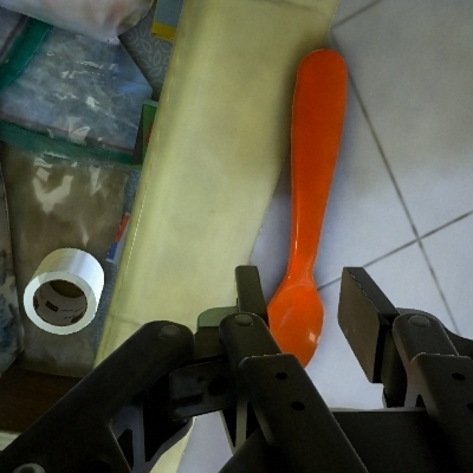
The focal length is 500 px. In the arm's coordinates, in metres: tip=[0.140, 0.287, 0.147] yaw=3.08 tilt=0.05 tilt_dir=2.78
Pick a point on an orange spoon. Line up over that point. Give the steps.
Orange spoon: pixel (317, 105)
Going straight down, the gripper lands at: (264, 228)
Gap right in the picture ≈ 0.018 m
Gap up in the picture ≈ 0.057 m
Picture right, in the arm's axes = (cos(yaw), sin(yaw)) = (cos(3.08), sin(3.08)) = (-0.998, 0.062)
Picture up, in the arm's axes = (-sin(yaw), cos(yaw)) = (-0.062, -0.998)
Move = gap right × picture right + gap up × picture up = 0.018 × (-0.998, 0.062) + 0.057 × (-0.062, -0.998) = (-0.021, -0.056) m
New position = tip + move = (0.140, 0.287) + (-0.021, -0.056) = (0.119, 0.231) m
Distance to move = √((-0.021)² + (-0.056)²) = 0.060 m
Lined up before the move (within 0.02 m)? 0.060 ≥ 0.02, so no
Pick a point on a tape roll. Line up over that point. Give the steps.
Tape roll: pixel (53, 315)
Going straight down, the gripper lands at: (264, 228)
Gap right in the picture ≈ -0.146 m
Gap up in the picture ≈ -0.132 m
Picture right, in the arm's axes = (cos(yaw), sin(yaw)) = (cos(3.08), sin(3.08)) = (-0.998, 0.062)
Picture up, in the arm's axes = (-sin(yaw), cos(yaw)) = (-0.062, -0.998)
Move = gap right × picture right + gap up × picture up = -0.146 × (-0.998, 0.062) + (-0.132) × (-0.062, -0.998) = (0.154, 0.123) m
New position = tip + move = (0.140, 0.287) + (0.154, 0.123) = (0.294, 0.410) m
Distance to move = √(0.154² + 0.123²) = 0.197 m
Lined up before the move (within 0.02 m)? 0.197 ≥ 0.02, so no
